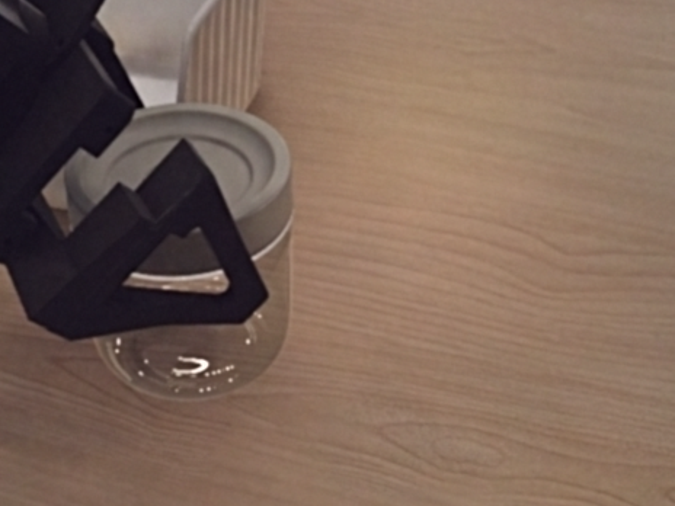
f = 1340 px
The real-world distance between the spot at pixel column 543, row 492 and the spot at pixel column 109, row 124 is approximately 19.6 cm.
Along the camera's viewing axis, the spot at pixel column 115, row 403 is 49.0 cm out.
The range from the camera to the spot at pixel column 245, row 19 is 59.4 cm.
